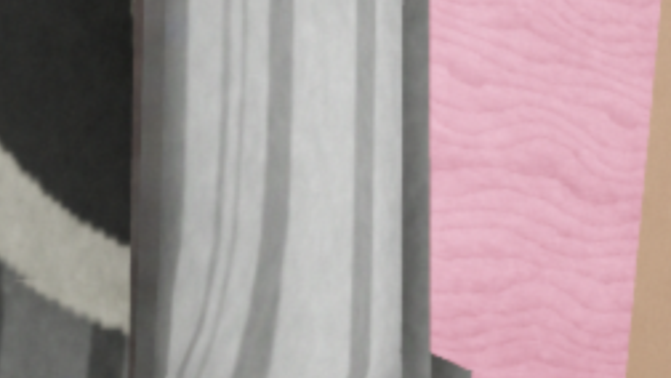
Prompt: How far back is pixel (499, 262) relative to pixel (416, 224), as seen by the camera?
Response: 5.3 inches

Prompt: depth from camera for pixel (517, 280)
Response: 14.0 inches

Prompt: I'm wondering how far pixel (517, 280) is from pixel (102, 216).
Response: 5.3 inches

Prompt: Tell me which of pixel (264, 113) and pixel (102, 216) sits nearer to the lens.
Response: pixel (264, 113)

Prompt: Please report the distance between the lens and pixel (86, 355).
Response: 9.9 inches

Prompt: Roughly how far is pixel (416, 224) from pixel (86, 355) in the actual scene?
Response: 2.7 inches

